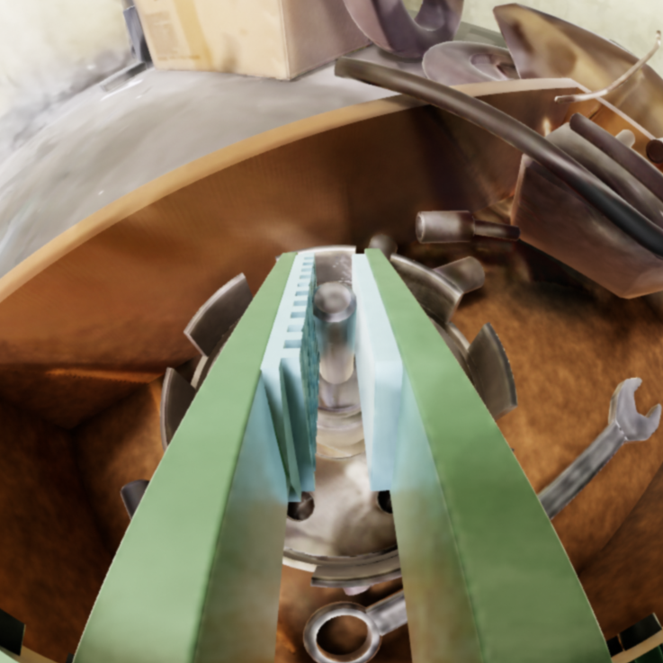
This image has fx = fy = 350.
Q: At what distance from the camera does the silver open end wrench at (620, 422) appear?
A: Approximately 159 mm.
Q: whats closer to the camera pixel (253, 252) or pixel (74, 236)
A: Pixel (74, 236).
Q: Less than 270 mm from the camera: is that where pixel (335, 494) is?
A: Yes.
